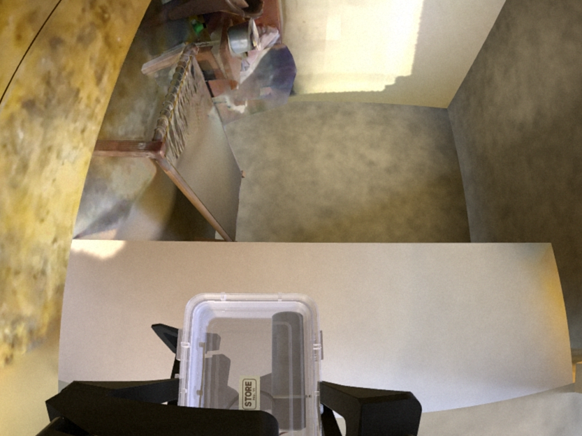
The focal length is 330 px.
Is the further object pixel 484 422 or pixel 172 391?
pixel 484 422

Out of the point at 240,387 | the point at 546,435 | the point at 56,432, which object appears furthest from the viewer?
the point at 546,435

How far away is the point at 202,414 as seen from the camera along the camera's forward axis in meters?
0.077

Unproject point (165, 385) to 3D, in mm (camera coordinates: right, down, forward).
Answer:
(-54, 73, 124)

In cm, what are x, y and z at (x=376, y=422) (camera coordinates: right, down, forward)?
(2.6, 6.0, 8.3)

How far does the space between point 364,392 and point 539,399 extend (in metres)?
1.321

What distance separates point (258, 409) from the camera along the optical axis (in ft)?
0.454

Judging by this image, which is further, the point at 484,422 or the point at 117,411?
the point at 484,422

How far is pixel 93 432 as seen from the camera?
64 millimetres

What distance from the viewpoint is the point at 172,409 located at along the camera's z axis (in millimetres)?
77

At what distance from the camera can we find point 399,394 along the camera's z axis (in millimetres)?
87

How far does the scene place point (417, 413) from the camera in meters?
0.084

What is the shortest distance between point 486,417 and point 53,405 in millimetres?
1257

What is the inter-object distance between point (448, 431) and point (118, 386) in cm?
116.6

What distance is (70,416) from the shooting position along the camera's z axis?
2.63 inches

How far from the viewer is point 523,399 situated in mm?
864

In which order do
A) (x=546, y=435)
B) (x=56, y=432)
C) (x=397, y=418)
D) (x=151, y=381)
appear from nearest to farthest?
(x=56, y=432)
(x=397, y=418)
(x=151, y=381)
(x=546, y=435)

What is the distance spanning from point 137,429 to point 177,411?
0.012m

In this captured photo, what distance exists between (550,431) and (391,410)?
1.429 meters

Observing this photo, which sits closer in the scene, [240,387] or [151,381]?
[151,381]

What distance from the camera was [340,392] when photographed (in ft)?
0.349

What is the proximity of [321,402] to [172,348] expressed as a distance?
275 mm

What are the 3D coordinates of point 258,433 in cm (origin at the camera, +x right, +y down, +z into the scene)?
(-0.7, 5.3, 6.9)
